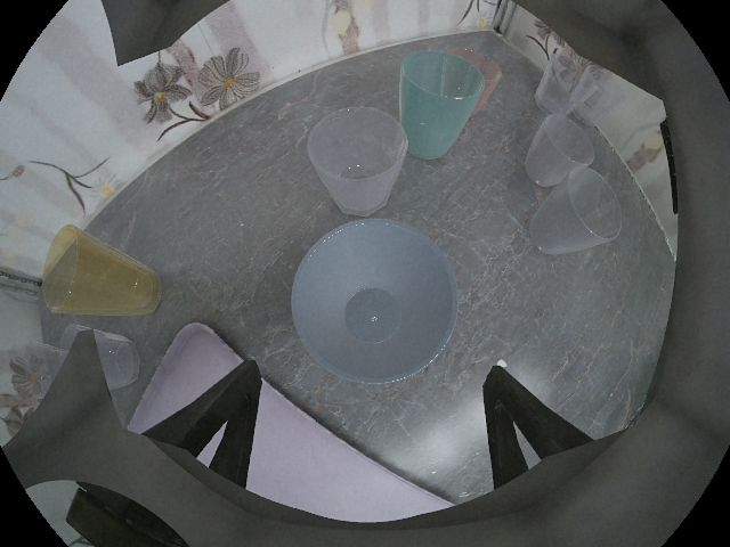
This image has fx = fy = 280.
The range from the camera to the blue glass seen at (389,275) is 224mm.
The distance from the camera to the surface at (650,148) is 290mm.
In this image, the depth of the surface at (203,500) is roughly 10mm.
